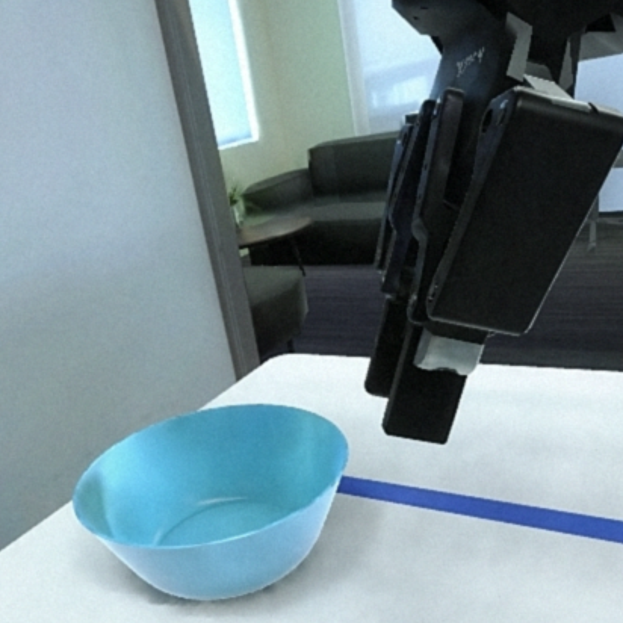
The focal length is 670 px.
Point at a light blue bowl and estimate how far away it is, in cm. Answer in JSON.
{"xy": [194, 505], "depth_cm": 50.4}
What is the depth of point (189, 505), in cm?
50.2
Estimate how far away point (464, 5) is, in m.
0.183
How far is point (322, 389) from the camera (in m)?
0.679
